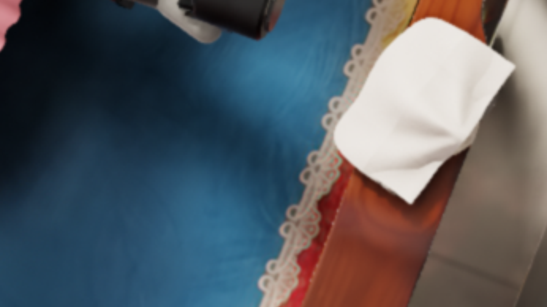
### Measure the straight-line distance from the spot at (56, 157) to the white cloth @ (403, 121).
Approximately 1.3 ft.

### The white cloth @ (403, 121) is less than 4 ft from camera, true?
No.

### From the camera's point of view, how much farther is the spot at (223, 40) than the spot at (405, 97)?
Approximately 0.9 ft.

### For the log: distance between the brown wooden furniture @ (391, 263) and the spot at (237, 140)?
Approximately 1.0 ft.

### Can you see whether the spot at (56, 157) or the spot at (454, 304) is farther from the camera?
The spot at (454, 304).

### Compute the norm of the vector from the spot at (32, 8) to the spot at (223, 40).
Approximately 0.6 ft.

